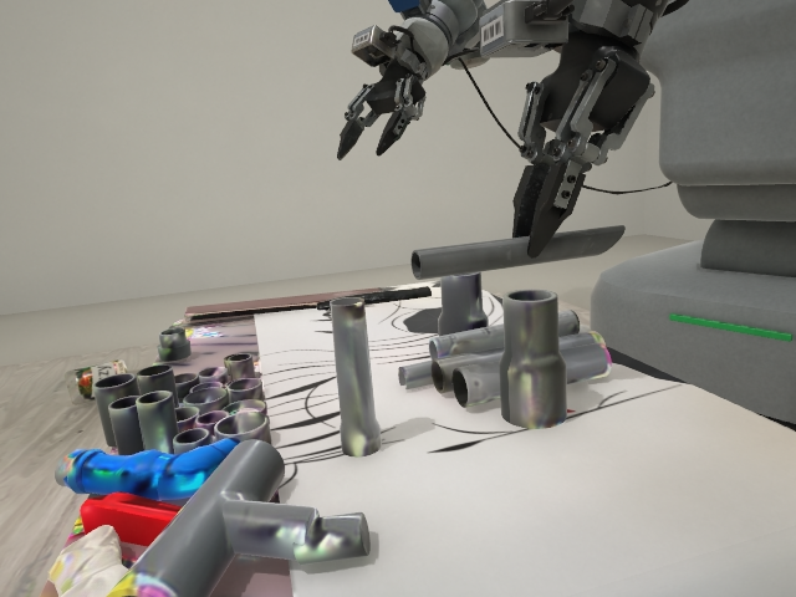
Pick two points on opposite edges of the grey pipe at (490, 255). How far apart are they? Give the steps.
Real span ≈ 14.6 cm
Endpoints: (411, 265), (618, 240)
Span in the image = √((618 - 411)² + (265 - 240)²) = 209 px
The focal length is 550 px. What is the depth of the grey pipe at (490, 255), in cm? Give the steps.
Distance = focal length · real span / span in the image = 550 · 14.6 / 209 = 38.4 cm
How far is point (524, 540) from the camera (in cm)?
25.0
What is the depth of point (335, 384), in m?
0.446
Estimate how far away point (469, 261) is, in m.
0.347
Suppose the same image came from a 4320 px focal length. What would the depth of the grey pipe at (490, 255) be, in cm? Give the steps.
Distance = focal length · real span / span in the image = 4320 · 14.6 / 209 = 301.8 cm
